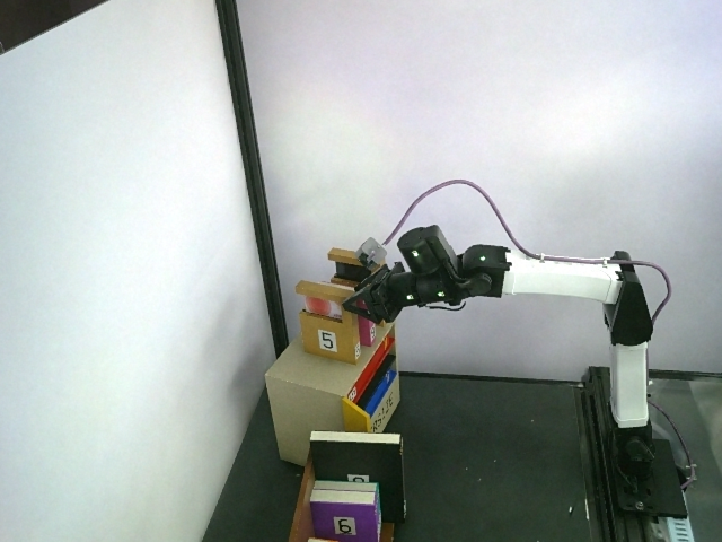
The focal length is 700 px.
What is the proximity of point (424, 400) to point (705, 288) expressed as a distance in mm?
637

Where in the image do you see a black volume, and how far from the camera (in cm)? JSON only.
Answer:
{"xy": [328, 453], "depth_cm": 118.8}

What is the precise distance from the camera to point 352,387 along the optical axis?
129.4cm

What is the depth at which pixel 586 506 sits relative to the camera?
1.291 meters

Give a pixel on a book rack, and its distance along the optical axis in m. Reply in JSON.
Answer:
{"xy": [305, 524], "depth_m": 1.151}

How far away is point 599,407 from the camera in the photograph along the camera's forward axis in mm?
1497

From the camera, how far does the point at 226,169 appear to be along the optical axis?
1353 mm

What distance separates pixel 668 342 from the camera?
1540mm

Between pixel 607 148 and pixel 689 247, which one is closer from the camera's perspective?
pixel 607 148

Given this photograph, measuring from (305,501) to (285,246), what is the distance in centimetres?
60.6

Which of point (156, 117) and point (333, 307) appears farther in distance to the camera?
point (333, 307)

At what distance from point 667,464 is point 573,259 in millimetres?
529

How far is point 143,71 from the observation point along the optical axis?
1019 millimetres

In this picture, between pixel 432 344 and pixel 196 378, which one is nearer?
pixel 196 378

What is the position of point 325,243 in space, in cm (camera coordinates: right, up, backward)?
(-7.9, 6.1, -154.1)

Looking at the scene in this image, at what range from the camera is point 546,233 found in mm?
1440

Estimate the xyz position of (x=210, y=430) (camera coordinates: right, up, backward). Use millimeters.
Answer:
(-287, -304, -1326)

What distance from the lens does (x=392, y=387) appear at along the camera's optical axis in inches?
58.58

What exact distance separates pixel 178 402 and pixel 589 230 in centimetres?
86.8
